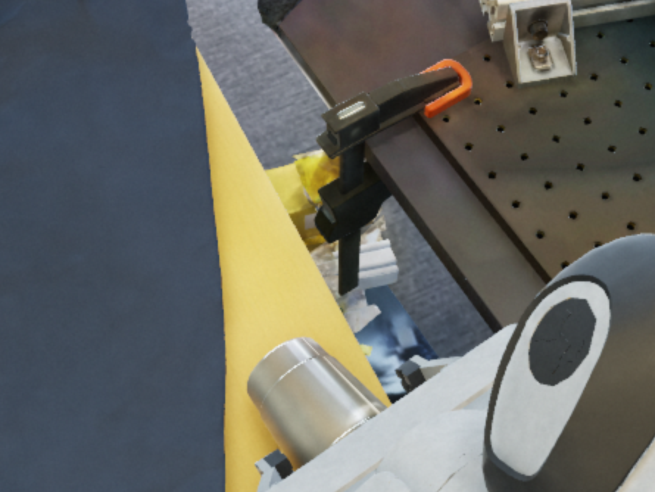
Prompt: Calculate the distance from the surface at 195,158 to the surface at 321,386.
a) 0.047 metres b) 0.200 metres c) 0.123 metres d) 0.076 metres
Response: b

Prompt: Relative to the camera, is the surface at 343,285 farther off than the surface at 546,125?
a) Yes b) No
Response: a

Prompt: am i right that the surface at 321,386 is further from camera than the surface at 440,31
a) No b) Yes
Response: a

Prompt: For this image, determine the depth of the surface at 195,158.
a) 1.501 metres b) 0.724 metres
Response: b

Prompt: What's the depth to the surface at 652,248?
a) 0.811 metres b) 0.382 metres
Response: b

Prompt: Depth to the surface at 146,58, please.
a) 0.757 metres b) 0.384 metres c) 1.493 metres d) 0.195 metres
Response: a

